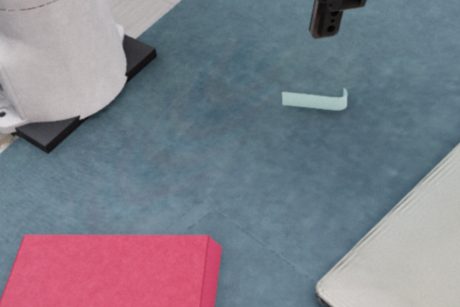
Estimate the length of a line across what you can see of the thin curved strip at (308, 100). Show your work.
Actual size ≈ 6.6 cm
Opposite edges: (282, 103), (347, 98)
Apparent size = √((347 - 282)² + (103 - 98)²) = 65 px
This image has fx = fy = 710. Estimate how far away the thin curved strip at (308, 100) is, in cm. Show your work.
Distance = focal length × actual size / apparent size = 710 × 6.6 / 65 = 72.1 cm
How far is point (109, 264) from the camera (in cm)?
58.9
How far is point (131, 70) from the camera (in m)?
0.781
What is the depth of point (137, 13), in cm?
208.3
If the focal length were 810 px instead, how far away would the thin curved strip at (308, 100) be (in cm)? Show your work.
Distance = focal length × actual size / apparent size = 810 × 6.6 / 65 = 82.2 cm
